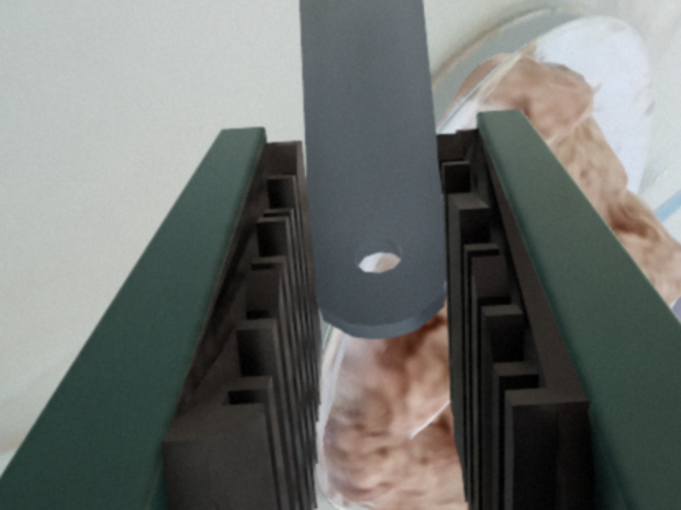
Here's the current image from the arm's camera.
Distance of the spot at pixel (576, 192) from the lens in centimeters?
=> 6.0 cm
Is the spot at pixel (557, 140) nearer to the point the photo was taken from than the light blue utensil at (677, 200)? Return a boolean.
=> true
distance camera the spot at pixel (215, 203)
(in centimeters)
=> 6.3 cm
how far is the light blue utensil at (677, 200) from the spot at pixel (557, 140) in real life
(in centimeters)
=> 20.7 cm
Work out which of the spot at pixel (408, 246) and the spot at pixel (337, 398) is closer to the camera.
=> the spot at pixel (408, 246)
